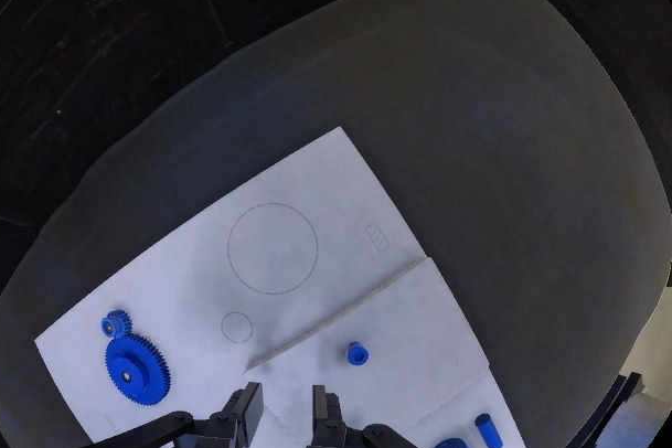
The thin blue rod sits 0.184 meters from the gripper's fingertips.
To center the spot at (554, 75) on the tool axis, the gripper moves 0.303 meters right and 0.278 meters up.
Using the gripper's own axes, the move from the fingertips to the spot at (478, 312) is 0.145 meters right, 0.031 meters up and 0.058 meters forward.
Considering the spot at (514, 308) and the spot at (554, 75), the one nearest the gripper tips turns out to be the spot at (514, 308).
